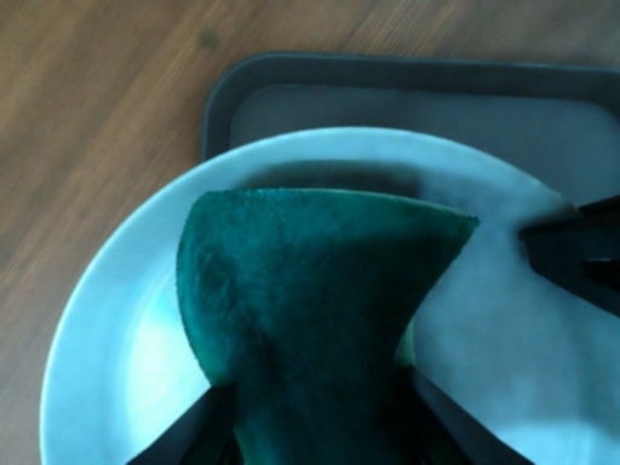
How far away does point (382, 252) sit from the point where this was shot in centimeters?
7.1 centimetres
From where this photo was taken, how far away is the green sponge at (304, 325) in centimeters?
7.4 centimetres
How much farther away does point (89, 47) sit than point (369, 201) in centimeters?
13.6 centimetres
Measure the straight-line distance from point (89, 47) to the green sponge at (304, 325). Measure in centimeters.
24.7 centimetres
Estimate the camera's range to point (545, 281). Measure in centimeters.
9.8 centimetres
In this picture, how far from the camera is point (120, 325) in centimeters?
10.4 centimetres
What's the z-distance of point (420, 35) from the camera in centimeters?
20.6 centimetres
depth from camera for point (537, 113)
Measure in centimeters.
20.4 centimetres
